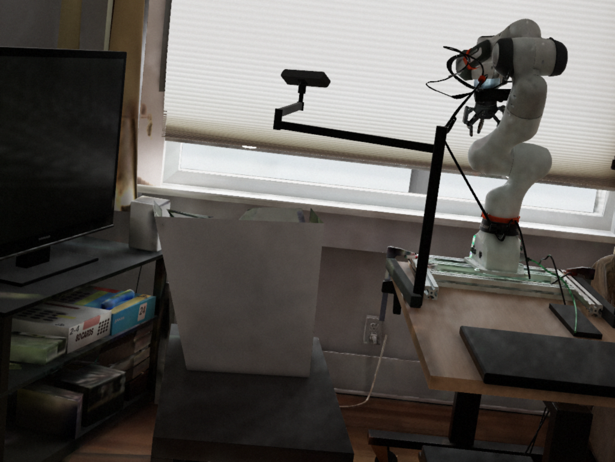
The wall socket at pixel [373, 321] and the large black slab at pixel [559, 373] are 6 feet apart.
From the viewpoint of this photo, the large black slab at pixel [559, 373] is 7 feet away.
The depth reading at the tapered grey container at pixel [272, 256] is 9 feet.
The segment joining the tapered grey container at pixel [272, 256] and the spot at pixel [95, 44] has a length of 5 feet.
